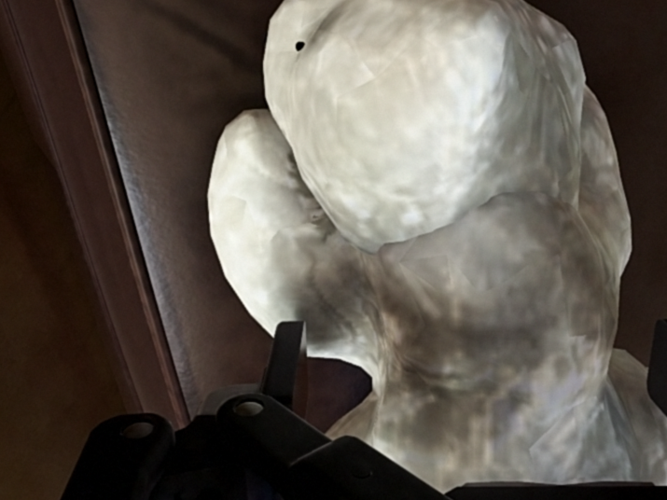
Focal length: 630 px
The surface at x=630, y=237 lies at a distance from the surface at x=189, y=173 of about five inches.
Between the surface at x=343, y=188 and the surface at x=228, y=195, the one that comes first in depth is the surface at x=343, y=188.
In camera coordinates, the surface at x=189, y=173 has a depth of seven inches.
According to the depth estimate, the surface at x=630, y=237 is seven inches from the camera.
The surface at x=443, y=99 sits four inches from the camera.
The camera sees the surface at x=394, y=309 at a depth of five inches.
